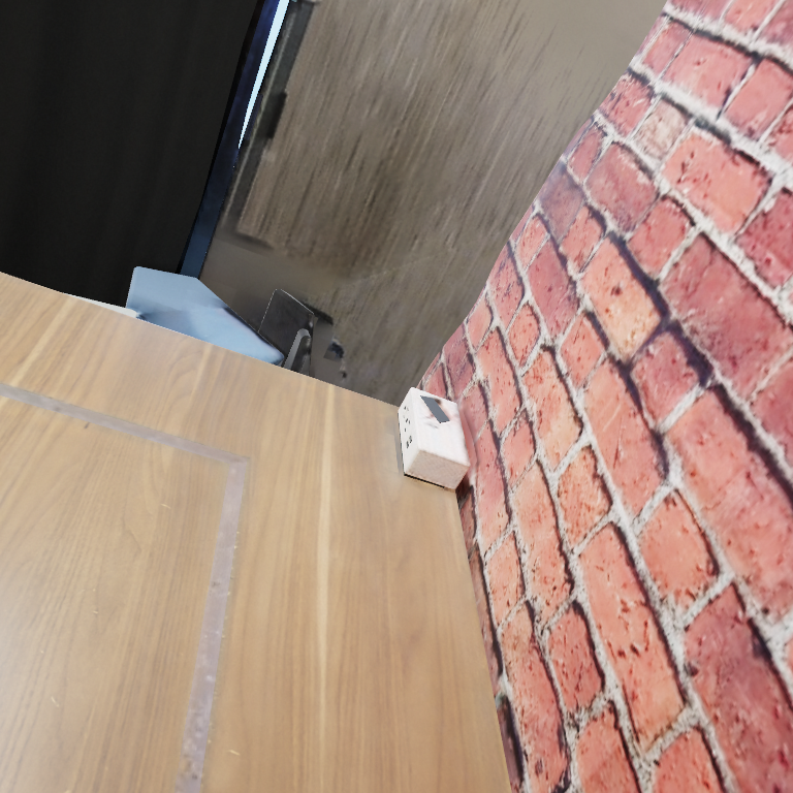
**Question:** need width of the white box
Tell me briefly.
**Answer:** 8.1 centimeters

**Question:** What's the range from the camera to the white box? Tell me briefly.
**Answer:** Maybe 97.4 centimeters.

